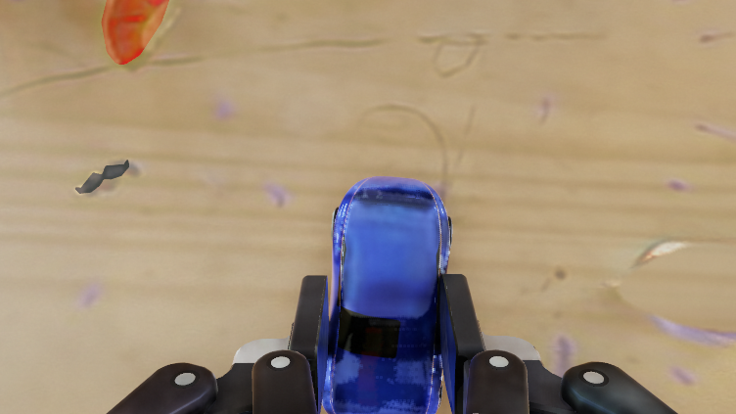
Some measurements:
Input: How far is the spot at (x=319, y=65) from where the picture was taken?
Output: 25.5cm
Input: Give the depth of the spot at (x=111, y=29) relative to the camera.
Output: 25.8cm
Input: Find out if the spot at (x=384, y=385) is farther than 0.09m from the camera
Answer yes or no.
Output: yes
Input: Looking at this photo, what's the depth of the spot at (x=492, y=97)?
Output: 25.1cm
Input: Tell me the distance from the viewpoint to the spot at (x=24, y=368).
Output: 24.1cm
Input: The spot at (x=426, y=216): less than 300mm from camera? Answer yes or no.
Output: yes
